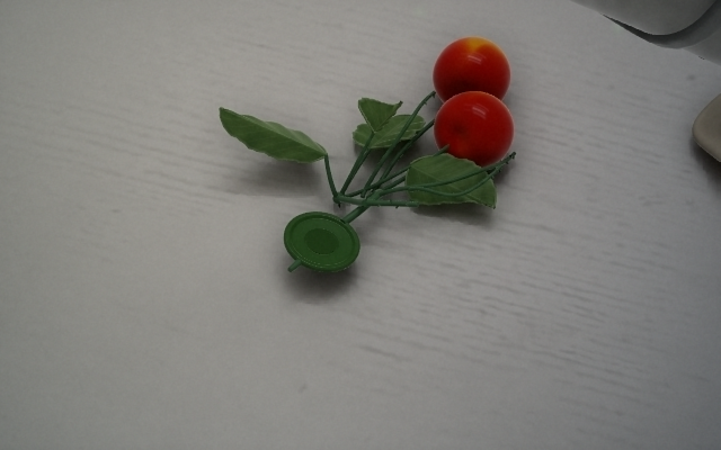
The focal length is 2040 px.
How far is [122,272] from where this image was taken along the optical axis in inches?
23.74

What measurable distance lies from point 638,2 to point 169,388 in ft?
1.18

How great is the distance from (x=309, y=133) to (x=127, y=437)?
0.12 metres

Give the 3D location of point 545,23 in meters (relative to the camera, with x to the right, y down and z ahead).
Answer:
(0.060, -0.066, 0.662)

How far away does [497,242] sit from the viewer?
603 mm

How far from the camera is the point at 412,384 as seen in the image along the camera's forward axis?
572mm

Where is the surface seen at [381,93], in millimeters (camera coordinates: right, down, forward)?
(7, -42, 645)

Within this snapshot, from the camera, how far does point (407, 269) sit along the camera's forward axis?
599 millimetres

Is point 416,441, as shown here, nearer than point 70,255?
Yes

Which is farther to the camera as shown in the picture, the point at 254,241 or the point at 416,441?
the point at 254,241

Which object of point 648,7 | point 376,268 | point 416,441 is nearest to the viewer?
point 648,7

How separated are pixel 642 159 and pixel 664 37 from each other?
381 millimetres

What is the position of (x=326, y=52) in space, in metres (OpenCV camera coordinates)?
(-0.011, -0.056, 0.658)

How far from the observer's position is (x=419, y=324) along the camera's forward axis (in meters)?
0.58

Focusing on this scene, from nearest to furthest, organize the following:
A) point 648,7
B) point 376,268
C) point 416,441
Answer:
point 648,7
point 416,441
point 376,268

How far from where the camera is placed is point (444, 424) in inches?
22.14

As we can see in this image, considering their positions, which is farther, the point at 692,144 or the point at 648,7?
the point at 692,144

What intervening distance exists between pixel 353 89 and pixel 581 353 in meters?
0.12

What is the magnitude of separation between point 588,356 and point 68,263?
0.514 ft

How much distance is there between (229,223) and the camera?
24.15 inches

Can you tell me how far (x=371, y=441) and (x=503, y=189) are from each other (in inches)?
3.89

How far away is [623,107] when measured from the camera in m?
0.64

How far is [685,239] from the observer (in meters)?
0.60
